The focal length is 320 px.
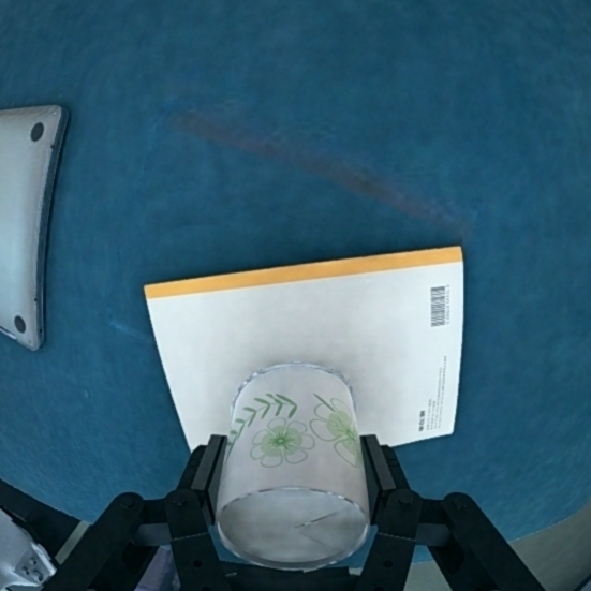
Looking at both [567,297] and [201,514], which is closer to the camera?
[201,514]

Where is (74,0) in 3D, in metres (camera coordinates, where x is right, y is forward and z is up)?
(-0.208, 0.155, 0.273)

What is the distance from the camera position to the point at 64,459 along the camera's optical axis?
0.266 m

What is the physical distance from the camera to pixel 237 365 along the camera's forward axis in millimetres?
209

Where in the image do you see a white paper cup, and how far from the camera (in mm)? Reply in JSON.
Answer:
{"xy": [294, 520], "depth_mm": 90}

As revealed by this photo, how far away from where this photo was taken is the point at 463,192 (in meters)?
0.184

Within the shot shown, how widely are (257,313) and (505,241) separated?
0.177m

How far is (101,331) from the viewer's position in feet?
0.731

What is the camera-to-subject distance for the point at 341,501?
0.289ft

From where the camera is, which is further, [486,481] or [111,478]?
[111,478]

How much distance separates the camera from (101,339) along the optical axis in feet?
0.736

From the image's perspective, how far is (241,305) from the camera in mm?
198

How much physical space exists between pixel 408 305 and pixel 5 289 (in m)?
0.329

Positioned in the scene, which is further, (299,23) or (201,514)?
(299,23)

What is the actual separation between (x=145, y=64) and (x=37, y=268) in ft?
0.595

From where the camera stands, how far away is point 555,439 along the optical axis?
0.736ft

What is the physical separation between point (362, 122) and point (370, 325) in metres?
0.128

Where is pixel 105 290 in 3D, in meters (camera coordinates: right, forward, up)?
(-0.144, 0.215, 0.003)
